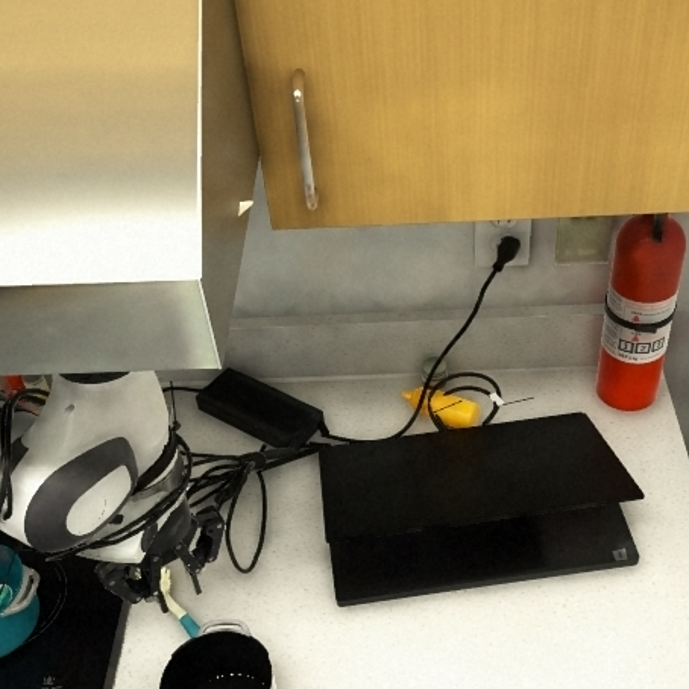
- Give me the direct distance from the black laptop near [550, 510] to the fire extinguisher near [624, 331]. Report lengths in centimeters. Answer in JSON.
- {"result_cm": 28.0}
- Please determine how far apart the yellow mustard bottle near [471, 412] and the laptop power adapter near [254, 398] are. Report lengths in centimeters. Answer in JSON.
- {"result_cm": 29.8}
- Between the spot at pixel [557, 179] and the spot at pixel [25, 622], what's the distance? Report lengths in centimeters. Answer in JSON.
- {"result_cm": 75.6}
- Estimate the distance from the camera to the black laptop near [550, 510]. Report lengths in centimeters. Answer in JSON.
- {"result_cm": 106.6}
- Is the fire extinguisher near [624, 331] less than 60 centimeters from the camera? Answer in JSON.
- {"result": false}
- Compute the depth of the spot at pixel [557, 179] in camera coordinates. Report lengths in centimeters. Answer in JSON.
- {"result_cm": 78.3}
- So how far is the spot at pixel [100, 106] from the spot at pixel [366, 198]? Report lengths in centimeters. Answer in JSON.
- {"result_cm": 26.8}
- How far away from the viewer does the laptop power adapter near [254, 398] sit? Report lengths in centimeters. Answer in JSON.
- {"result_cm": 134.9}
